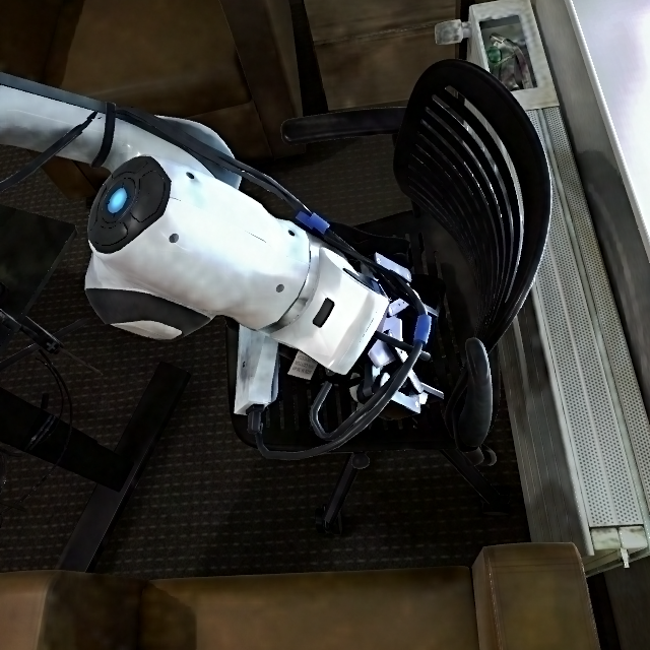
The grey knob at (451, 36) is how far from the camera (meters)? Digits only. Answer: 1.27
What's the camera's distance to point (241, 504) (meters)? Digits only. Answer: 1.51
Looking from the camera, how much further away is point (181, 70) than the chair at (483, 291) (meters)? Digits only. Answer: 0.73
